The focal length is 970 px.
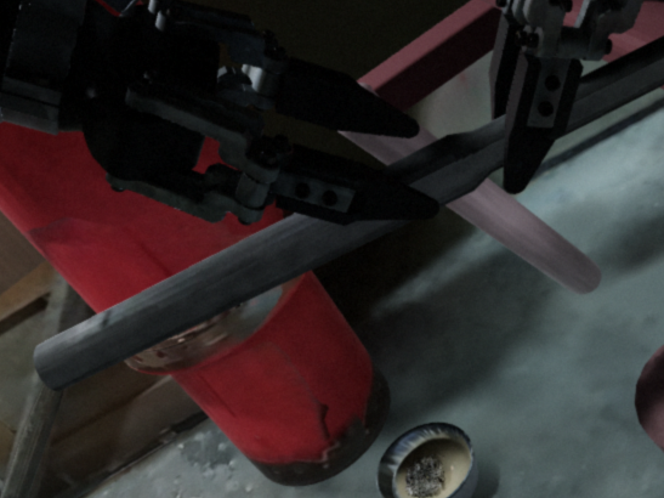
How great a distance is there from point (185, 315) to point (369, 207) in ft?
0.349

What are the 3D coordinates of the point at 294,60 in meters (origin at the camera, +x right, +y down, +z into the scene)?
(-0.015, -0.077, 0.395)

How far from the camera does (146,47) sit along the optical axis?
35.3 cm

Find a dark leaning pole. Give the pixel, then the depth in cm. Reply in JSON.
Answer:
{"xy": [37, 419], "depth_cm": 110.2}

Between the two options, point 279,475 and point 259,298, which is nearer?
point 259,298

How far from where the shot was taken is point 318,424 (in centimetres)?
96.0

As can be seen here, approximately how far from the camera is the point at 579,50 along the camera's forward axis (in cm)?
32.2

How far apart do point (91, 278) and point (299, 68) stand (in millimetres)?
482

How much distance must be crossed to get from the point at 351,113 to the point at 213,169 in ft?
0.276

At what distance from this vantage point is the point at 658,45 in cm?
35.9

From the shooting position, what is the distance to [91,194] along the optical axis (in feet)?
2.503

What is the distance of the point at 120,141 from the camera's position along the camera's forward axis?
0.317 metres

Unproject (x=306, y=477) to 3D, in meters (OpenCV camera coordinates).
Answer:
(-0.027, 0.239, 1.000)

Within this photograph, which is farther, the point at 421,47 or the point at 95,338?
the point at 421,47

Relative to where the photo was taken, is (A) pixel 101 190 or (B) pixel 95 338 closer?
(B) pixel 95 338

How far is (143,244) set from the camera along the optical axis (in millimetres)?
796

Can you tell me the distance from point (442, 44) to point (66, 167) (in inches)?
11.81

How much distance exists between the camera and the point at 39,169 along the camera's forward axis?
0.746 meters
